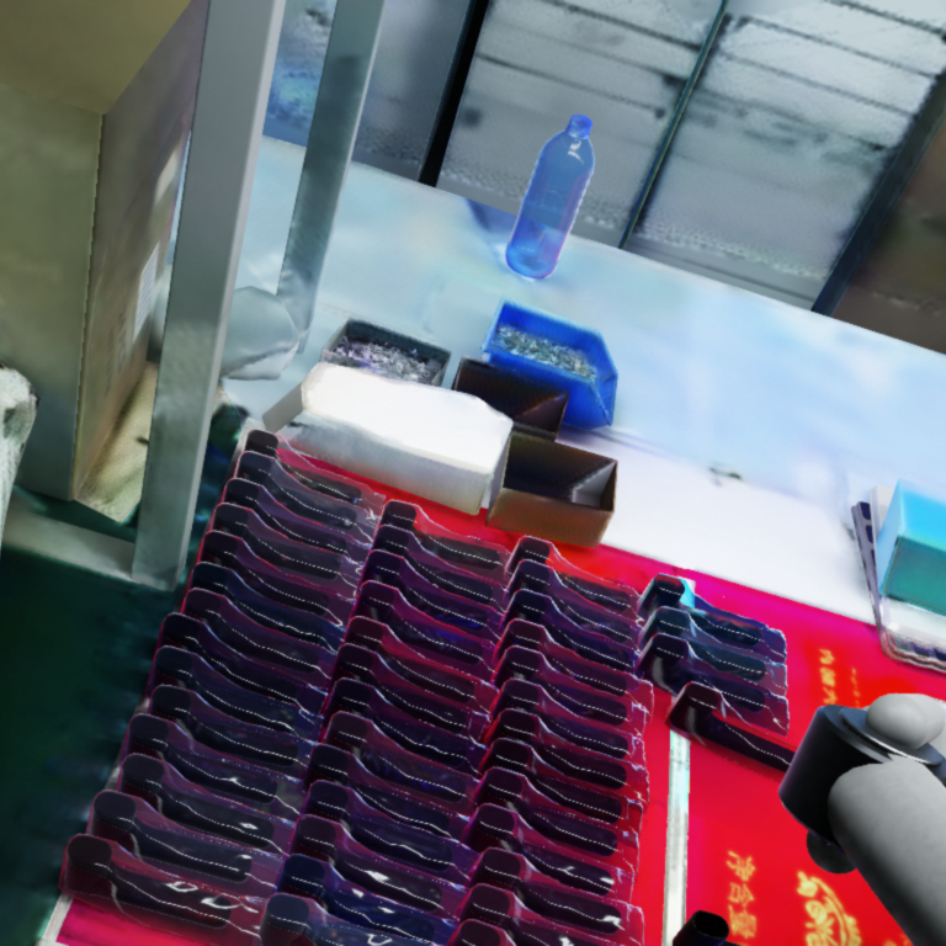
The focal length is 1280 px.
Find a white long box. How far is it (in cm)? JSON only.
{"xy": [455, 432], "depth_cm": 139.5}
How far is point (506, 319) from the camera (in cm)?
162.3
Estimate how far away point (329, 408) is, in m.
1.37
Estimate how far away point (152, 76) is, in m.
1.11
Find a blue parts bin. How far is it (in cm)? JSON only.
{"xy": [585, 410], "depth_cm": 156.2}
